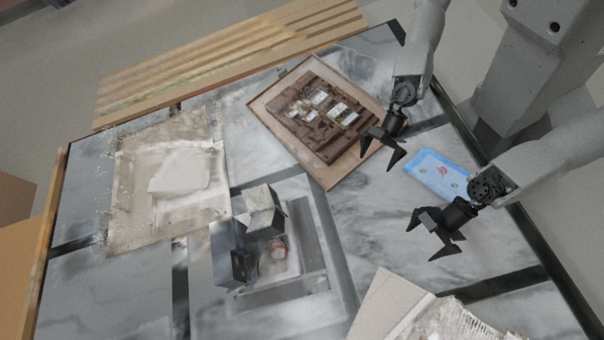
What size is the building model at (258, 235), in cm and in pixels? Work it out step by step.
Physical span: about 40.5 cm
Edge pixels: (245, 189), (278, 303)
Apparent span = sqrt((278 - 245)^2 + (303 - 189)^2) = 119 px
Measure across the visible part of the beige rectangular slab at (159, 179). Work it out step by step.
Physical span: about 50.1 cm
Edge pixels: (111, 191), (226, 165)
Apparent span = sqrt((226 - 111)^2 + (191 - 165)^2) = 118 px
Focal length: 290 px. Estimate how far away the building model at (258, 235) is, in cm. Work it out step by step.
Distance from the camera = focal length * physical span / apparent span = 290 * 40.5 / 119 = 98.7 cm
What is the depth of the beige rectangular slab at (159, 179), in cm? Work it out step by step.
Distance from the camera = focal length * physical span / apparent span = 290 * 50.1 / 118 = 123.1 cm
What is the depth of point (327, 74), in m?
1.38
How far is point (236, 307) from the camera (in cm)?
100.7
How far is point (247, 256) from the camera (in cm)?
97.6
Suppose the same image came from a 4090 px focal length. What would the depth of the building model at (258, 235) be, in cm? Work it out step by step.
Distance from the camera = focal length * physical span / apparent span = 4090 * 40.5 / 119 = 1392.0 cm
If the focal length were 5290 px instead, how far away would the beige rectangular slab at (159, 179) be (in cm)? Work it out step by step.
Distance from the camera = focal length * physical span / apparent span = 5290 * 50.1 / 118 = 2246.0 cm
